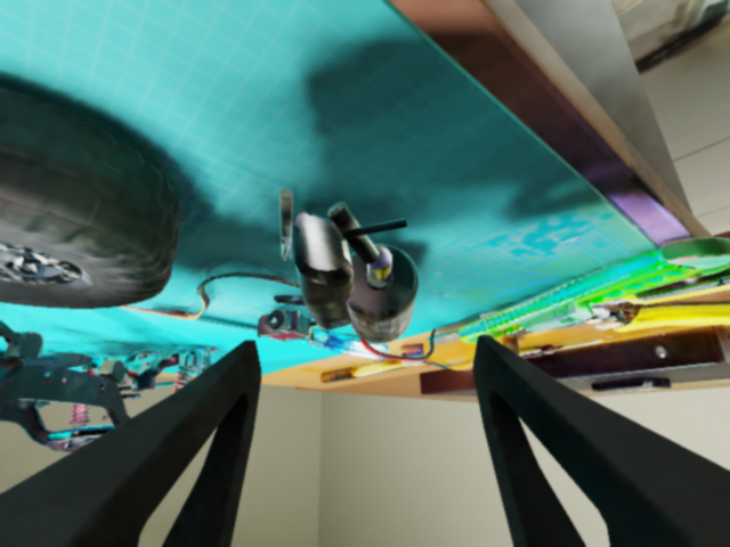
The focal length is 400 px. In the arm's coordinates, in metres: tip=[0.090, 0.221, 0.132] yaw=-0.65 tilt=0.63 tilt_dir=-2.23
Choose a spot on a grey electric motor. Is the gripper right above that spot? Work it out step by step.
Grey electric motor: at (374, 302)
Going straight down, the gripper lands at: (364, 217)
Offset right in the picture ≈ 0.004 m
Offset up in the picture ≈ -0.016 m
Picture right, in the arm's axes = (cos(yaw), sin(yaw)) = (cos(-0.65), sin(-0.65)) = (0.796, -0.605)
Picture up, in the arm's axes = (-sin(yaw), cos(yaw)) = (0.605, 0.796)
Move = offset right · picture right + offset up · picture up = 0.004 · (0.796, -0.605) + (-0.016) · (0.605, 0.796) = (-0.006, -0.015) m
Target = tip + move = (0.090, 0.221) + (-0.006, -0.015) = (0.084, 0.206) m
Distance to move = √((-0.006)² + (-0.015)²) = 0.016 m
Lined up (within 0.02 m)? 0.016 < 0.02, so yes
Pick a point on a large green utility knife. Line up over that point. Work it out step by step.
Large green utility knife: at (666, 261)
Going straight down, the gripper lands at: (364, 217)
Offset right in the picture ≈ 0.120 m
Offset up in the picture ≈ -0.028 m
Picture right, in the arm's axes = (cos(yaw), sin(yaw)) = (cos(-0.65), sin(-0.65)) = (0.796, -0.605)
Picture up, in the arm's axes = (-sin(yaw), cos(yaw)) = (0.605, 0.796)
Move = offset right · picture right + offset up · picture up = 0.120 · (0.796, -0.605) + (-0.028) · (0.605, 0.796) = (0.079, -0.095) m
Target = tip + move = (0.090, 0.221) + (0.079, -0.095) = (0.169, 0.126) m
Distance to move = √(0.079² + (-0.095)²) = 0.124 m
Already lined up (within 0.02 m)? 0.124 ≥ 0.02, so no
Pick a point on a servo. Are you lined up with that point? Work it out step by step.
Servo: at (283, 327)
Going straight down, the gripper lands at: (364, 217)
Offset right in the picture ≈ -0.046 m
Offset up in the picture ≈ -0.098 m
Picture right, in the arm's axes = (cos(yaw), sin(yaw)) = (cos(-0.65), sin(-0.65)) = (0.796, -0.605)
Picture up, in the arm's axes = (-sin(yaw), cos(yaw)) = (0.605, 0.796)
Move = offset right · picture right + offset up · picture up = -0.046 · (0.796, -0.605) + (-0.098) · (0.605, 0.796) = (-0.096, -0.050) m
Target = tip + move = (0.090, 0.221) + (-0.096, -0.050) = (-0.006, 0.171) m
Distance to move = √((-0.096)² + (-0.050)²) = 0.108 m
Lined up (within 0.02 m)? 0.108 ≥ 0.02, so no
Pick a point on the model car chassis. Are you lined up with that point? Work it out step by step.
Model car chassis: at (90, 380)
Going straight down, the gripper lands at: (364, 217)
Offset right in the picture ≈ -0.155 m
Offset up in the picture ≈ -0.109 m
Picture right, in the arm's axes = (cos(yaw), sin(yaw)) = (cos(-0.65), sin(-0.65)) = (0.796, -0.605)
Picture up, in the arm's axes = (-sin(yaw), cos(yaw)) = (0.605, 0.796)
Move = offset right · picture right + offset up · picture up = -0.155 · (0.796, -0.605) + (-0.109) · (0.605, 0.796) = (-0.189, 0.007) m
Target = tip + move = (0.090, 0.221) + (-0.189, 0.007) = (-0.099, 0.228) m
Distance to move = √((-0.189)² + 0.007²) = 0.189 m
Lined up (within 0.02 m)? 0.189 ≥ 0.02, so no
